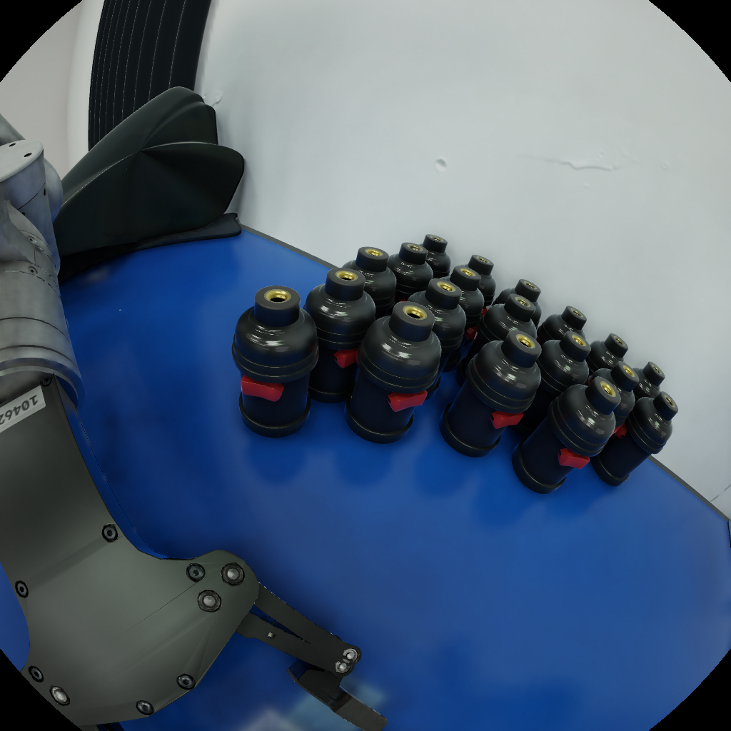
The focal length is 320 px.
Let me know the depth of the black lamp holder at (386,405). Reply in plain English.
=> The camera is 15.3 centimetres from the black lamp holder at (386,405).
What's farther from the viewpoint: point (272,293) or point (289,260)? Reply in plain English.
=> Point (289,260) is farther.
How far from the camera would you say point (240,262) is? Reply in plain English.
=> About 29.8 centimetres from the camera.
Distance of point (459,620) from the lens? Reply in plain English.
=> Estimated at 10.4 centimetres.
